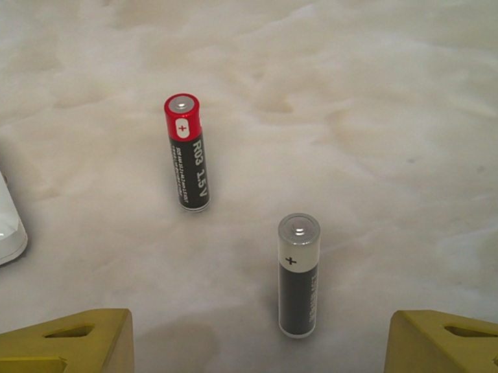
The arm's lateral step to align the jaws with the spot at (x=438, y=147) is 3 inches right.
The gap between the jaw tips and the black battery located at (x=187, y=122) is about 4 inches.
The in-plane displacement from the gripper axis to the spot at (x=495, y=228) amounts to 3 inches right and 2 inches down.
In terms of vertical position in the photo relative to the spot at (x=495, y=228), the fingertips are further down.
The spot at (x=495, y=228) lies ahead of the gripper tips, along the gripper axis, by 4 inches.
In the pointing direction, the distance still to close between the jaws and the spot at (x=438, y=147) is 6 inches.
